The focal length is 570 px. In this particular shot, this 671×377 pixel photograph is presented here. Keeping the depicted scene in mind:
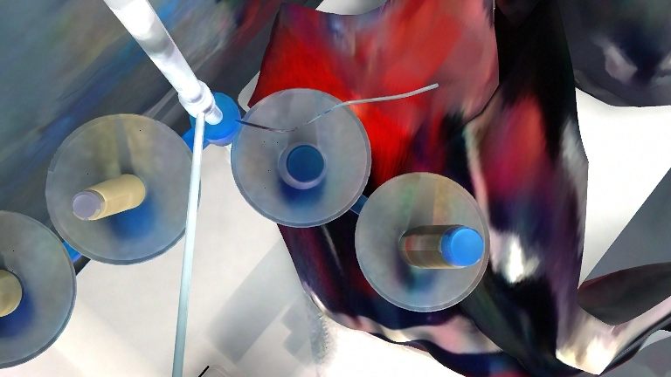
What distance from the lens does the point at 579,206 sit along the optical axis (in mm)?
592

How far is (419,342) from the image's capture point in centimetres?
66.0

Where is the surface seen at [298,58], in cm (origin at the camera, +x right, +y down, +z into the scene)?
(-4.1, -14.3, 62.1)

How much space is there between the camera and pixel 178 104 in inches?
28.96

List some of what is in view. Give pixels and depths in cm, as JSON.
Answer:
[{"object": "thread stand", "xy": [399, 198], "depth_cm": 52.7}, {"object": "tan thread spool", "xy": [106, 195], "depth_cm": 38.7}]

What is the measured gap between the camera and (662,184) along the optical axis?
1505mm

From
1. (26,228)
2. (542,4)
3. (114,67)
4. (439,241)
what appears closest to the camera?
(439,241)

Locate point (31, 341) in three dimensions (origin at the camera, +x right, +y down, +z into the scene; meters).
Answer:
(-0.249, 0.125, 0.462)

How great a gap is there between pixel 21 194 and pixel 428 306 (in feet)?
1.343

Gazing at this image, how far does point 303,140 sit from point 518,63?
10.55 inches

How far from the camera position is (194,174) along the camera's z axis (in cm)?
39.5

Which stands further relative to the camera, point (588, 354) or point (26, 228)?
point (588, 354)

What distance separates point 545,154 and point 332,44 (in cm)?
25.8

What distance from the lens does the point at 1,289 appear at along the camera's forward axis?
0.429 metres

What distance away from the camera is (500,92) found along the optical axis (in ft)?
2.022

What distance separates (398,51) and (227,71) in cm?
30.1

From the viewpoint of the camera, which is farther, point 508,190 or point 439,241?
point 508,190

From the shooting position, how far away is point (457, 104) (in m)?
0.609
